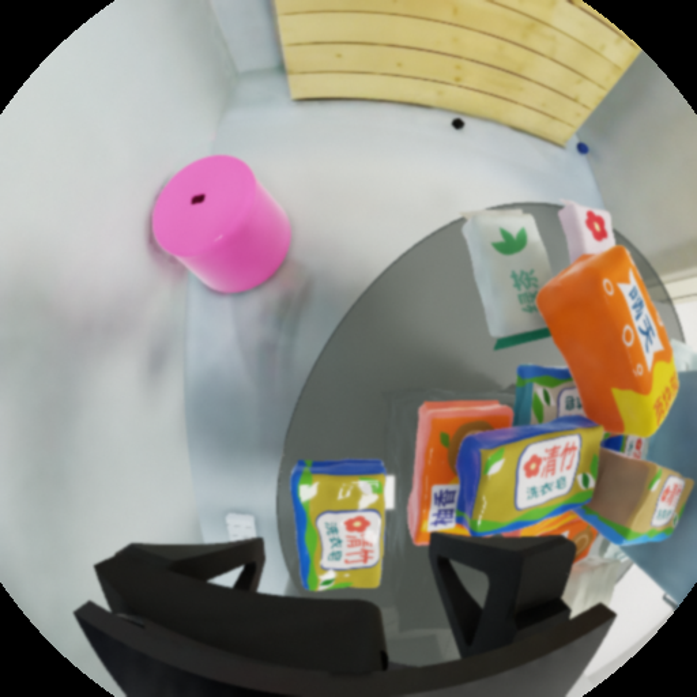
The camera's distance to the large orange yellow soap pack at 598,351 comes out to 13.4cm.
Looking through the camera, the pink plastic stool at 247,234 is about 46.4cm away.
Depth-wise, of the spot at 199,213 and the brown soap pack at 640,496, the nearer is the brown soap pack at 640,496.
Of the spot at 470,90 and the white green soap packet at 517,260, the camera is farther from the spot at 470,90.
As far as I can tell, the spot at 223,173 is 41.8cm from the camera.
